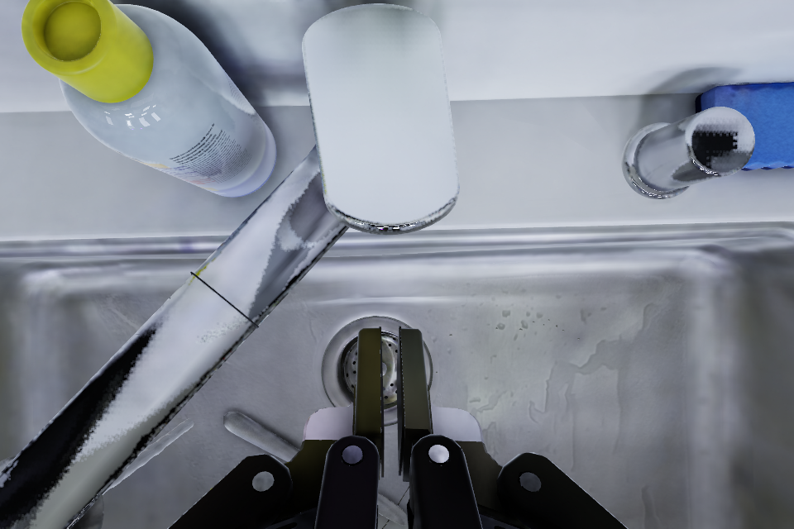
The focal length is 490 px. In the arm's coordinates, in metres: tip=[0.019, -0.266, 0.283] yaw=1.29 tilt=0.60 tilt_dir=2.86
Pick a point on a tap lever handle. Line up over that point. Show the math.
Tap lever handle: pixel (382, 176)
Spot straight below the gripper: (375, 286)
Offset right in the image ≈ -0.003 m
Offset up in the image ≈ 0.052 m
Image right, in the arm's axes = (cos(yaw), sin(yaw)) = (cos(1.29), sin(1.29)) = (0.277, 0.961)
Image up, in the arm's axes = (-sin(yaw), cos(yaw)) = (-0.961, 0.277)
Move = offset right × image right + offset up × image up = -0.003 × (0.277, 0.961) + 0.052 × (-0.961, 0.277) = (-0.051, 0.012) m
New position = tip + move = (0.019, -0.266) + (-0.051, 0.012) = (-0.032, -0.254) m
Length of the move = √((-0.051)² + 0.012²) = 0.052 m
Lined up before the move (within 0.02 m)? 0.052 ≥ 0.02, so no
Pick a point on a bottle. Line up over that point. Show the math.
Bottle: pixel (184, 103)
Spot straight below the gripper: (375, 286)
Offset right in the image ≈ -0.083 m
Offset up in the image ≈ 0.092 m
Image right, in the arm's axes = (cos(yaw), sin(yaw)) = (cos(1.29), sin(1.29)) = (0.277, 0.961)
Image up, in the arm's axes = (-sin(yaw), cos(yaw)) = (-0.961, 0.277)
Move = offset right × image right + offset up × image up = -0.083 × (0.277, 0.961) + 0.092 × (-0.961, 0.277) = (-0.111, -0.054) m
New position = tip + move = (0.019, -0.266) + (-0.111, -0.054) = (-0.092, -0.320) m
Length of the move = √((-0.111)² + (-0.054)²) = 0.123 m
Lined up before the move (within 0.02 m)? 0.123 ≥ 0.02, so no
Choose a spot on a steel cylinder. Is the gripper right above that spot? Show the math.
Steel cylinder: pixel (720, 152)
Spot straight below the gripper: (375, 286)
Offset right in the image ≈ 0.205 m
Offset up in the image ≈ 0.094 m
Image right, in the arm's axes = (cos(yaw), sin(yaw)) = (cos(1.29), sin(1.29)) = (0.277, 0.961)
Image up, in the arm's axes = (-sin(yaw), cos(yaw)) = (-0.961, 0.277)
Move = offset right × image right + offset up × image up = 0.205 × (0.277, 0.961) + 0.094 × (-0.961, 0.277) = (-0.034, 0.223) m
New position = tip + move = (0.019, -0.266) + (-0.034, 0.223) = (-0.015, -0.043) m
Length of the move = √((-0.034)² + 0.223²) = 0.226 m
Lined up (within 0.02 m)? 0.226 ≥ 0.02, so no
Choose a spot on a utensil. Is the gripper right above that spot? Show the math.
Utensil: pixel (264, 436)
Spot straight below the gripper: (375, 286)
Offset right in the image ≈ -0.115 m
Offset up in the image ≈ -0.155 m
Image right, in the arm's axes = (cos(yaw), sin(yaw)) = (cos(1.29), sin(1.29)) = (0.277, 0.961)
Image up, in the arm's axes = (-sin(yaw), cos(yaw)) = (-0.961, 0.277)
Move = offset right × image right + offset up × image up = -0.115 × (0.277, 0.961) + (-0.155) × (-0.961, 0.277) = (0.117, -0.153) m
New position = tip + move = (0.019, -0.266) + (0.117, -0.153) = (0.136, -0.419) m
Length of the move = √(0.117² + (-0.153)²) = 0.193 m
Lined up (within 0.02 m)? 0.193 ≥ 0.02, so no
